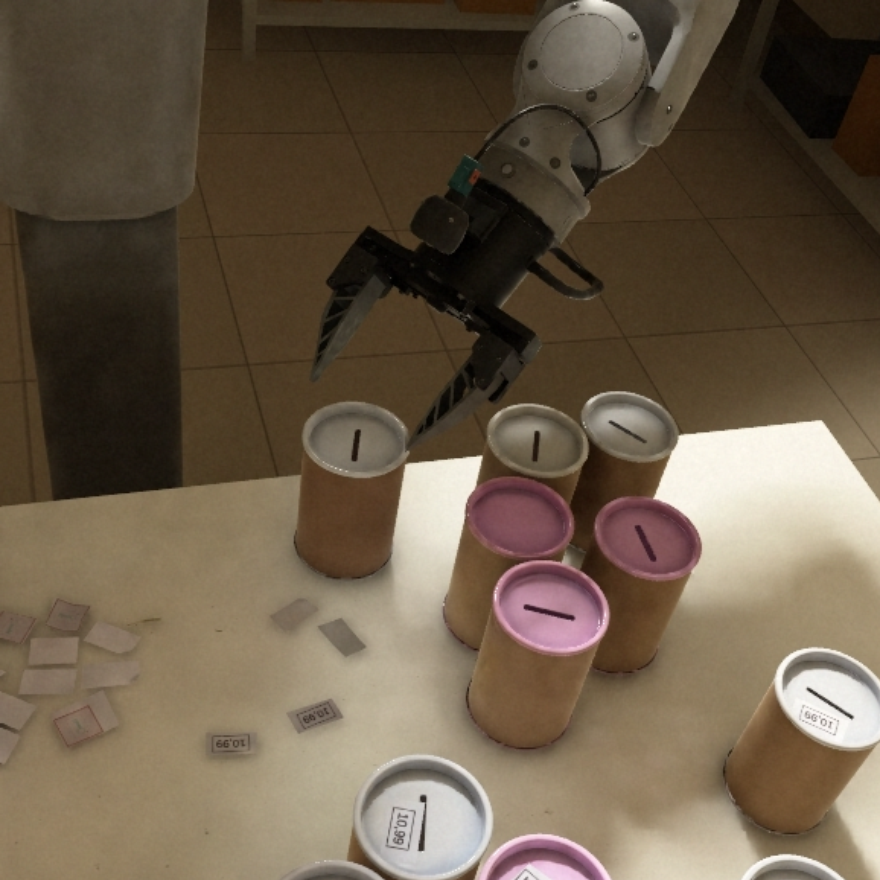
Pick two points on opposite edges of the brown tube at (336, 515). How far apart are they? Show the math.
Real size ≈ 6.8 cm
Edges: (298, 511), (395, 522)
Size in the image = sqrt((395 - 298)^2 + (522 - 511)^2) = 98 px
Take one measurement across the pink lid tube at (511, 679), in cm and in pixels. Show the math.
Real size ≈ 6.8 cm
Edges: (475, 667), (575, 703)
Size in the image = sqrt((575 - 475)^2 + (703 - 667)^2) = 106 px
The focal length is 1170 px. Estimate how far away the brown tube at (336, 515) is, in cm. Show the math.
Distance from the camera = focal length * real size / size in the image = 1170 * 6.8 / 98 = 81.2 cm
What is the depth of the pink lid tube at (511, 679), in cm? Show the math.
Distance from the camera = focal length * real size / size in the image = 1170 * 6.8 / 106 = 75.1 cm
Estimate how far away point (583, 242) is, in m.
2.595
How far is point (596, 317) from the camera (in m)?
2.408
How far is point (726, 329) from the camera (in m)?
2.456
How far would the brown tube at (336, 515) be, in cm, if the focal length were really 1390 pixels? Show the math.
Distance from the camera = focal length * real size / size in the image = 1390 * 6.8 / 98 = 96.4 cm
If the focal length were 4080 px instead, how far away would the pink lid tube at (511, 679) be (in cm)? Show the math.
Distance from the camera = focal length * real size / size in the image = 4080 * 6.8 / 106 = 261.7 cm
